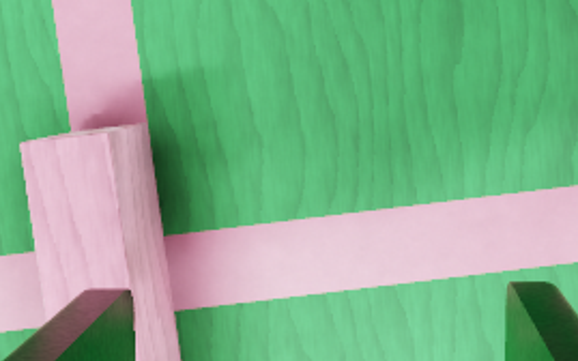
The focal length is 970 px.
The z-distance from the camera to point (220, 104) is 7.0 in.
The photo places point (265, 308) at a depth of 7.1 in.
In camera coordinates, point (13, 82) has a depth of 7.1 in.
